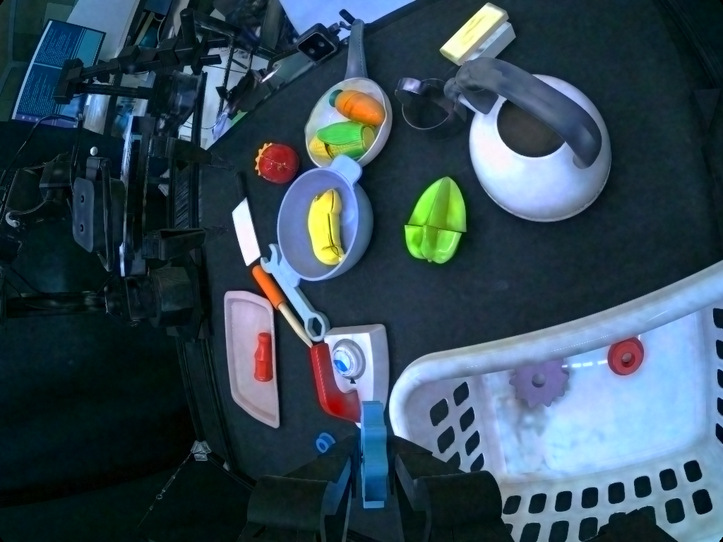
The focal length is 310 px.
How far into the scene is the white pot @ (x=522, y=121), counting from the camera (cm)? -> 23.1 cm.
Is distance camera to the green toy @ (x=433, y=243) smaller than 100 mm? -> No.
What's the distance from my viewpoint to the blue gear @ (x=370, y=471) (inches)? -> 4.0 in.
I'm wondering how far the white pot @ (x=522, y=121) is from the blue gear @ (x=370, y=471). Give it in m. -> 0.285 m.
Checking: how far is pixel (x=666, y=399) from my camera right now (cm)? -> 15.3 cm.
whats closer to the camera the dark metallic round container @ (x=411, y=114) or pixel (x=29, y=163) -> The dark metallic round container @ (x=411, y=114).
